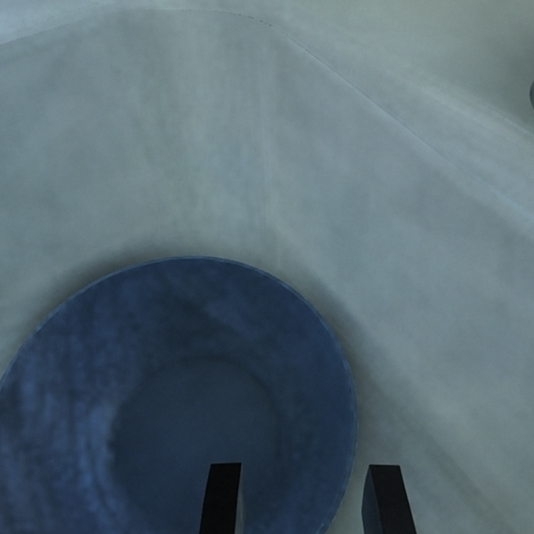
Question: If the jaws kept going straight ahead, would they pass within 51 mm of the spot at pixel (499,183)?
Answer: nope

Question: If the jaws kept going straight ahead, would they pass within 20 mm of the spot at pixel (263,275)?
Answer: nope

Question: distance from fingertips to the spot at pixel (72,177)? Reply in plain English.
Answer: 183 mm in a straight line.

Question: How far ahead of the fingertips is the spot at pixel (263,275), measured along the gripper's pointing direction? Reply in plain English.
Answer: 142 mm from the fingertips.

Question: How far in front of the tool tip does the spot at pixel (499,183) sit along the gripper's pointing direction, ignoring sideways offset? Reply in plain English.
Answer: That'd be 57 mm.

